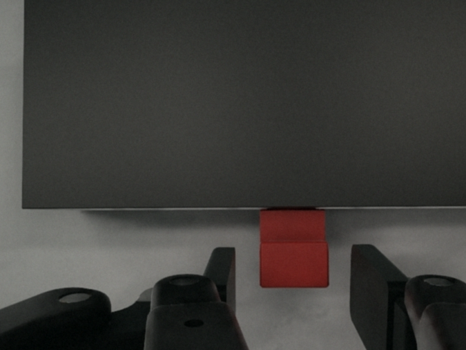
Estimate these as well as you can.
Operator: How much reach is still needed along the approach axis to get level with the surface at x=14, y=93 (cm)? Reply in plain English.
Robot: 3.8 cm or so.
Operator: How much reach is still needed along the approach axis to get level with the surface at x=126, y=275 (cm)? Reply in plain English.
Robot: 2.7 cm or so.
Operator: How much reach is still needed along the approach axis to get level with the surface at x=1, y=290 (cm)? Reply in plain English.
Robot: 2.7 cm or so.
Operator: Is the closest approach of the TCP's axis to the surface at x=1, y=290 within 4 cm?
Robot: no
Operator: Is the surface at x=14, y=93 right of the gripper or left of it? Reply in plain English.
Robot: Left for the surface at x=14, y=93.
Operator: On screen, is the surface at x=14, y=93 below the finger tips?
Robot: No.
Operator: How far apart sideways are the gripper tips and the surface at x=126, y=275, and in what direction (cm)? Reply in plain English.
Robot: 5.6 cm to the left.
